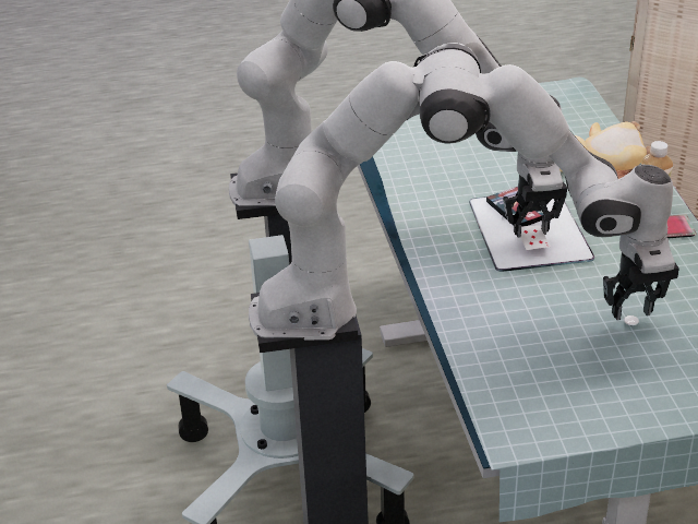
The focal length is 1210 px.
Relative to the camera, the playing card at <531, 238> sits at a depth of 2.7 meters.
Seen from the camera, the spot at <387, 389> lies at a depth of 3.4 meters.
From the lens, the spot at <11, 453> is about 3.3 meters away.
